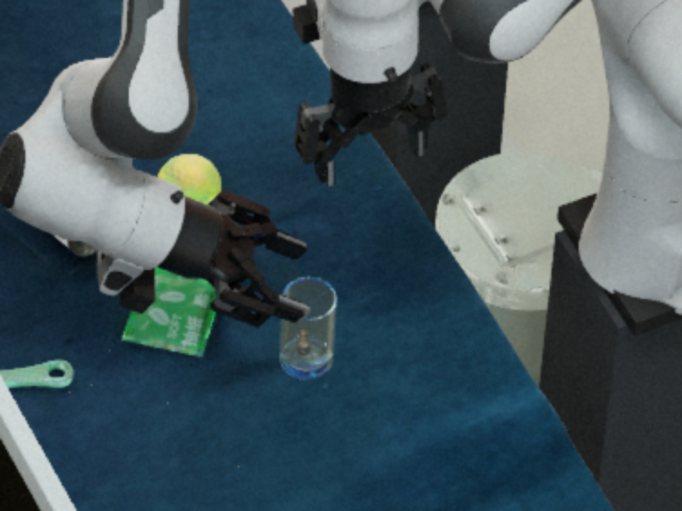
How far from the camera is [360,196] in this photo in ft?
12.85

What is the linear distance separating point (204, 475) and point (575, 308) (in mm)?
474

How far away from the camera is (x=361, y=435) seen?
3.72 m

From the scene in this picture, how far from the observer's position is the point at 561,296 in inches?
155.14

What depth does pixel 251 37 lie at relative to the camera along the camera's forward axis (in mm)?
4056

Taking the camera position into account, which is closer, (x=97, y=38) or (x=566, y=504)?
(x=566, y=504)

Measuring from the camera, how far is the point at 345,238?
3.88m

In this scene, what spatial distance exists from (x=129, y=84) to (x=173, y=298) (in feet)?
1.33

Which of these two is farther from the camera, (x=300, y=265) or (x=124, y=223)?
(x=300, y=265)

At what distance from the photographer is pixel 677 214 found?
3737mm

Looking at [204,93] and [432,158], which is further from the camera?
[432,158]

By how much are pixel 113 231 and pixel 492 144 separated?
35.79 inches

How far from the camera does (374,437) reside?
3718mm

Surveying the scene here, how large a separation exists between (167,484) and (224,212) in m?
0.28

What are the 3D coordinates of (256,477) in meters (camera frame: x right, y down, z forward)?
(-0.084, 0.220, 3.684)

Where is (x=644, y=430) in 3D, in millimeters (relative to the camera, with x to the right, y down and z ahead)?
(325, 187, 3988)

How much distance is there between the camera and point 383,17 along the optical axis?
3.33 m
